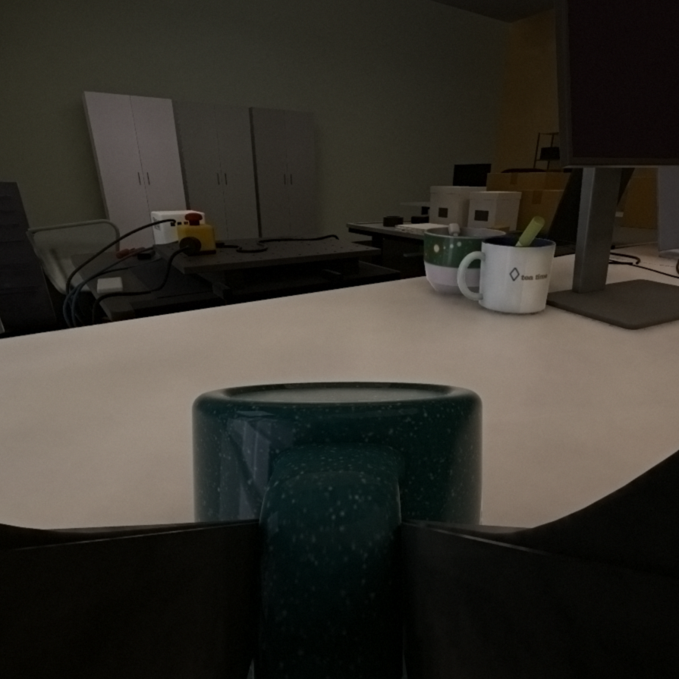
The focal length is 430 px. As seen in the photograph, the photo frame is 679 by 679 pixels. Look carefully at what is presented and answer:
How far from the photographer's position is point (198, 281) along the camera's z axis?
1.102 m

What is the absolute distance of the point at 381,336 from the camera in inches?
20.57

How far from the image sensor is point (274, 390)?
6.96 inches

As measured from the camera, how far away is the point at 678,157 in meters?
0.513

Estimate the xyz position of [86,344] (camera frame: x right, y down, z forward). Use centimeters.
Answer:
(-28.7, 0.7, 50.6)

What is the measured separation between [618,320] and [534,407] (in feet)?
0.938

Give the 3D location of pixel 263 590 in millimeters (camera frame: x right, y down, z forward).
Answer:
(-12, 42, 71)

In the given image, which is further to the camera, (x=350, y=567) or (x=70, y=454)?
(x=70, y=454)

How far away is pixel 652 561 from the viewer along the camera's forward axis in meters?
0.016

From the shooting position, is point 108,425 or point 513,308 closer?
point 108,425

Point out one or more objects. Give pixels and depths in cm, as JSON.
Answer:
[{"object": "white mug", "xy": [526, 282], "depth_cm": 57.8}]

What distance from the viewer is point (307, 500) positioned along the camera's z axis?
77mm

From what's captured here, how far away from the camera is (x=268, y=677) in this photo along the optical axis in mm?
68

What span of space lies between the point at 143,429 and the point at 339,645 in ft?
0.995

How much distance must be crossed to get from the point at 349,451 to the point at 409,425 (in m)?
0.019

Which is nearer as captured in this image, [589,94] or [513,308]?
[589,94]

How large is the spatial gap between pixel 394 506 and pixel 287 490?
2.0 centimetres

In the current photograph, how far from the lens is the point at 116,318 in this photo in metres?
0.861
